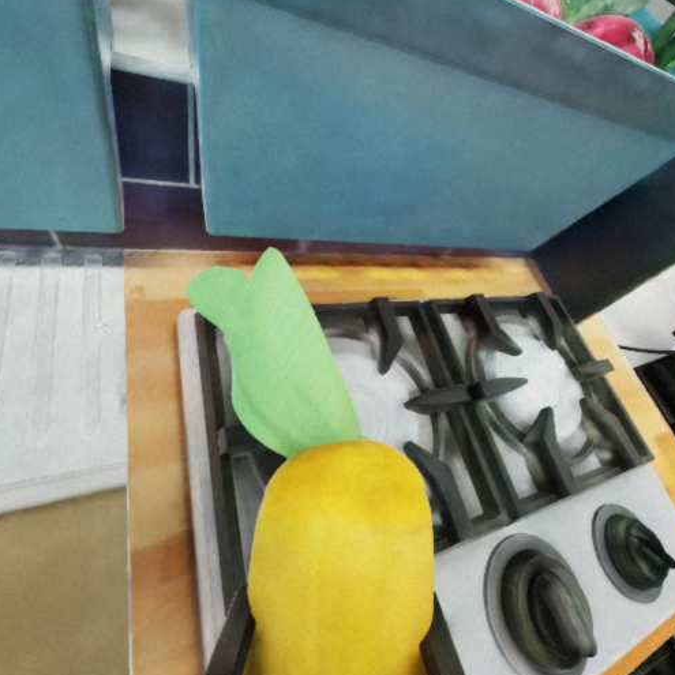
Query: Robot self-check: advance 10cm in gripper direction; still short of the stove knob at pixel [529, 585]? (Y/N)
Result: N
Query: to reach the stove knob at pixel [529, 585] do the jaws go right? (Y/N)
Result: Y
